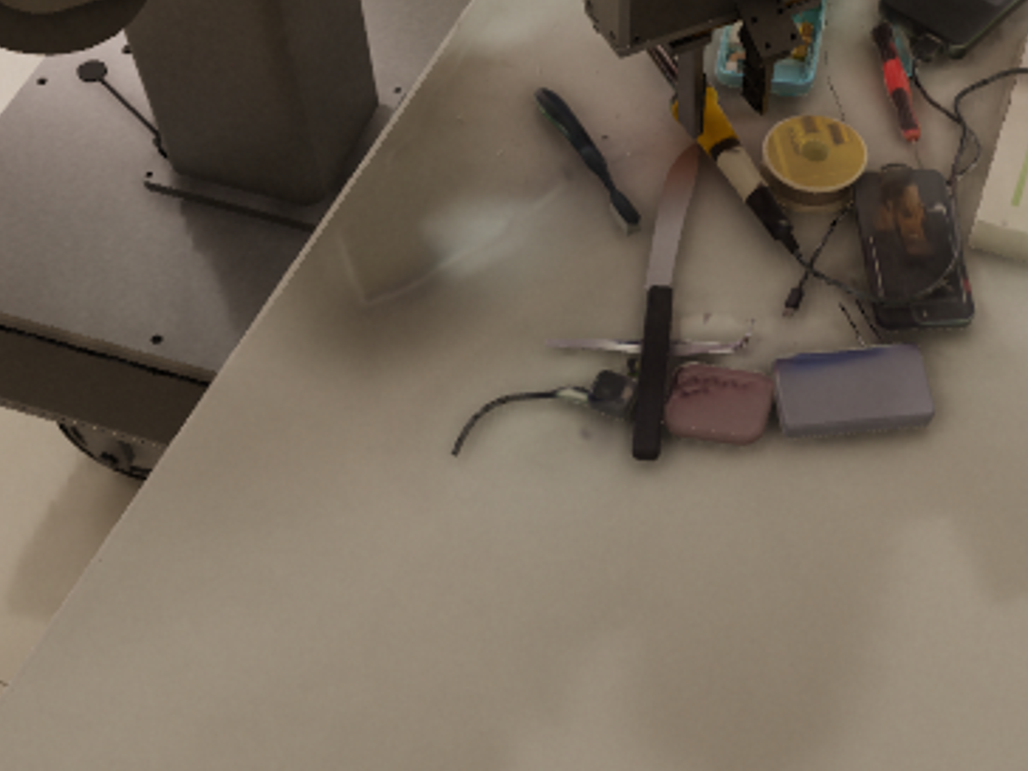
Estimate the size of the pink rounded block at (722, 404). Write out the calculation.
Actual size ≈ 5.7 cm
Opposite edges: (667, 396), (770, 411)
Size in pixels = sqrt((770 - 667)^2 + (411 - 396)^2) = 104 px
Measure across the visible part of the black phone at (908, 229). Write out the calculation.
Actual size ≈ 5.8 cm
Opposite edges: (858, 239), (951, 222)
Size in pixels = sqrt((951 - 858)^2 + (239 - 222)^2) = 95 px
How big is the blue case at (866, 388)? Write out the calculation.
Actual size ≈ 8.7 cm
Opposite edges: (774, 398), (928, 383)
Size in pixels = sqrt((928 - 774)^2 + (398 - 383)^2) = 155 px
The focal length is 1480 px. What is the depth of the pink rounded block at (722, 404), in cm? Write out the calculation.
Distance from the camera = focal length * actual size / size in pixels = 1480 * 5.7 / 104 = 81.1 cm
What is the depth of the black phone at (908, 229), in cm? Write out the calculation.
Distance from the camera = focal length * actual size / size in pixels = 1480 * 5.8 / 95 = 90.4 cm
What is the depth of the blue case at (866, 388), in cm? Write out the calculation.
Distance from the camera = focal length * actual size / size in pixels = 1480 * 8.7 / 155 = 83.1 cm
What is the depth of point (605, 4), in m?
0.778
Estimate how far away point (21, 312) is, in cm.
125.7
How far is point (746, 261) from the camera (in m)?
0.880
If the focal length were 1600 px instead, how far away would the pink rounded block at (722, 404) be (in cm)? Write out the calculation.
Distance from the camera = focal length * actual size / size in pixels = 1600 * 5.7 / 104 = 87.7 cm
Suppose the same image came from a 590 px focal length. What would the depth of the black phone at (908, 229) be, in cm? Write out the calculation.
Distance from the camera = focal length * actual size / size in pixels = 590 * 5.8 / 95 = 36.0 cm
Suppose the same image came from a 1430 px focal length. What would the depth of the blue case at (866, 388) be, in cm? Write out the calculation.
Distance from the camera = focal length * actual size / size in pixels = 1430 * 8.7 / 155 = 80.3 cm
